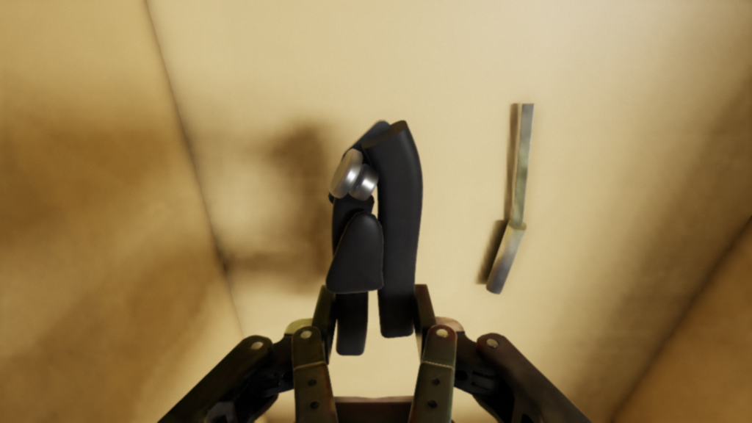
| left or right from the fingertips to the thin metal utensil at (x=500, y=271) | Right |
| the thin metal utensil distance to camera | 0.224 m |
